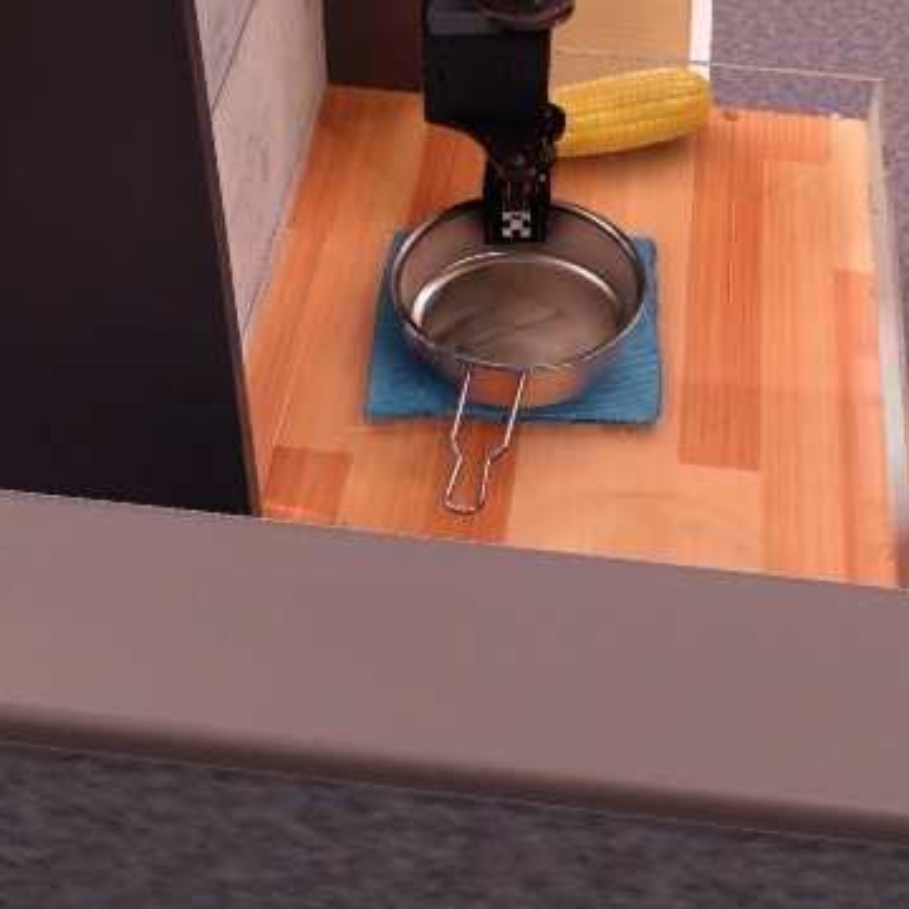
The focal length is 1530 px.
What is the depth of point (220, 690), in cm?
23.4
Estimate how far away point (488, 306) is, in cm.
61.6
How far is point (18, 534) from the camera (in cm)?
25.1
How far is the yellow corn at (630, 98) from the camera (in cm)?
66.2
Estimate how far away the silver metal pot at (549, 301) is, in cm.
57.4
